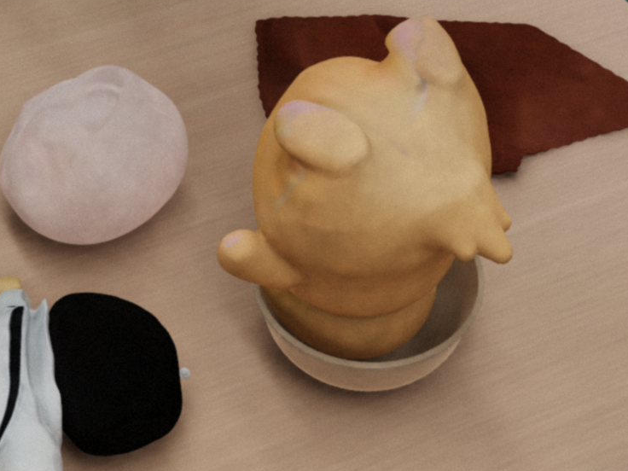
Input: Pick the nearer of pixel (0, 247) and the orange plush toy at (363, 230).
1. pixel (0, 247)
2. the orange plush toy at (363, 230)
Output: 2
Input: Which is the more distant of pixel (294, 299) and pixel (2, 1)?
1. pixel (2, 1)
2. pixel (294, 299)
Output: 1
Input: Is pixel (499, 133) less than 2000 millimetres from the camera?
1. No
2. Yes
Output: 2
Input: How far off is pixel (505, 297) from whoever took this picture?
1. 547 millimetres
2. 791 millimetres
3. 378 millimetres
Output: 2
